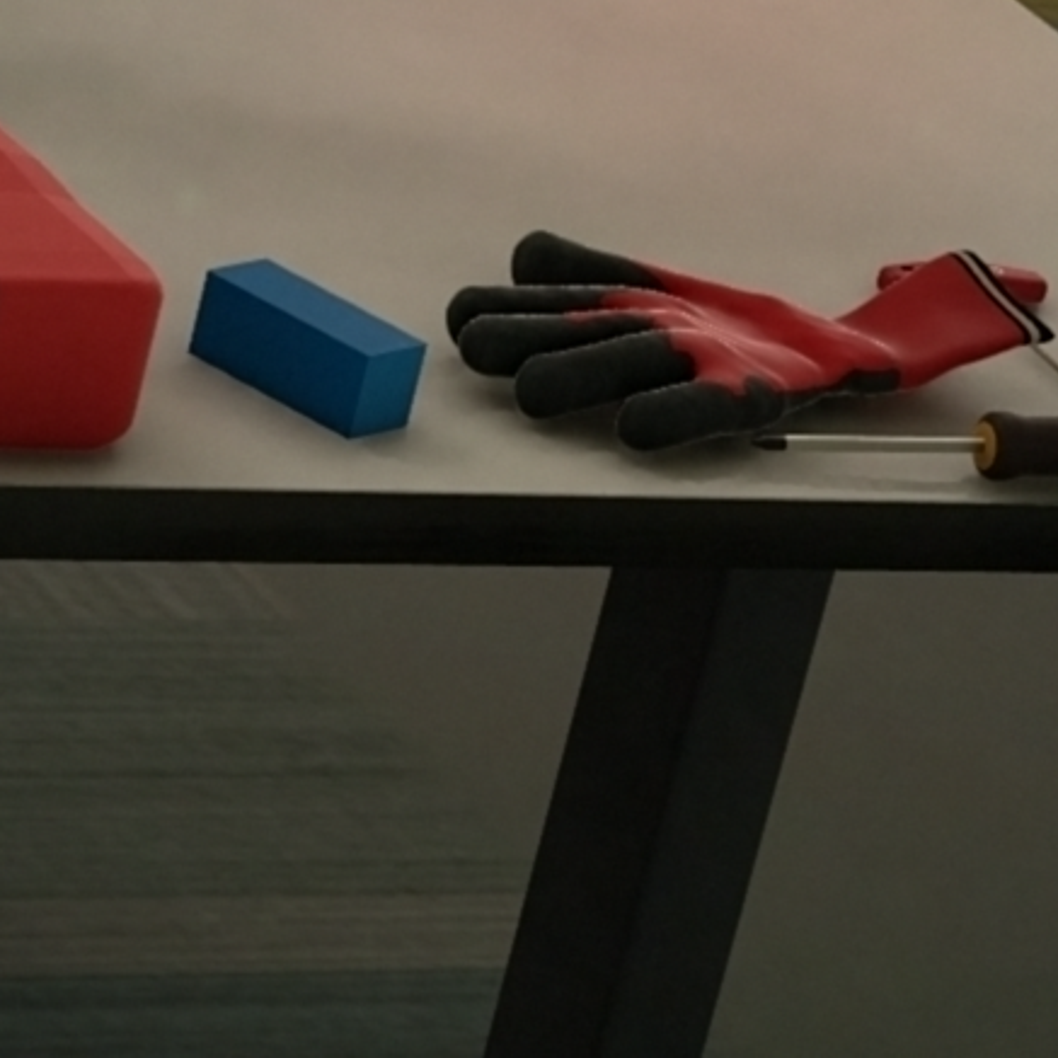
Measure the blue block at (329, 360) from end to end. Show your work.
Actual size: about 9.2 cm
Opposite edges: (201, 292), (411, 404)
Size in the image = sqrt((411 - 201)^2 + (404 - 292)^2) = 238 px
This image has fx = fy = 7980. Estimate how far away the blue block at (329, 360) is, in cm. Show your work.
Distance from the camera = focal length * actual size / size in the image = 7980 * 9.2 / 238 = 308.5 cm
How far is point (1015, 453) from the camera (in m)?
3.102
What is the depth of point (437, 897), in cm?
445.3
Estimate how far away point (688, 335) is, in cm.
307.8
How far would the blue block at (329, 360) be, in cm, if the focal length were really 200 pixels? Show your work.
Distance from the camera = focal length * actual size / size in the image = 200 * 9.2 / 238 = 7.7 cm
